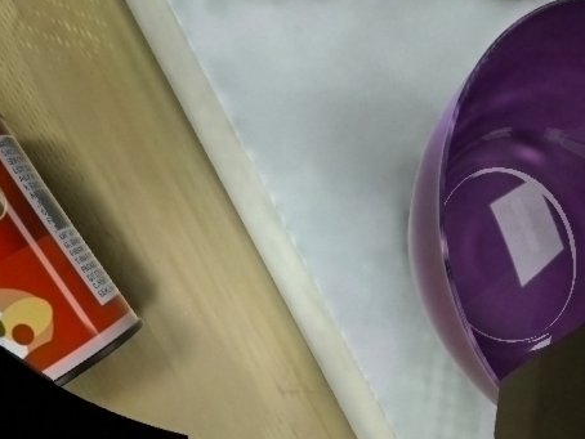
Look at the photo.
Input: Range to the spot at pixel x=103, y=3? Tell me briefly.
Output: It's about 26.7 cm away.
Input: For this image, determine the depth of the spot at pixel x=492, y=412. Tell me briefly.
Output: The depth is 25.7 cm.
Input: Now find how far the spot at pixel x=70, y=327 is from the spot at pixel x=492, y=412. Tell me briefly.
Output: It's about 16.7 cm.
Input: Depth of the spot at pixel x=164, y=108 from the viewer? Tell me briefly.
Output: The depth is 26.9 cm.
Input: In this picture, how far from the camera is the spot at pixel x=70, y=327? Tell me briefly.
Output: About 19.4 cm from the camera.
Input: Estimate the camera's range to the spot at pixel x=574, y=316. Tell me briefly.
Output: Looks like 27.6 cm.
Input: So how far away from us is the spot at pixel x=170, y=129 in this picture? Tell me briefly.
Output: Close to 26.8 cm.
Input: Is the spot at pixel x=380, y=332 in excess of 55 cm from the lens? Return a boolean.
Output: false
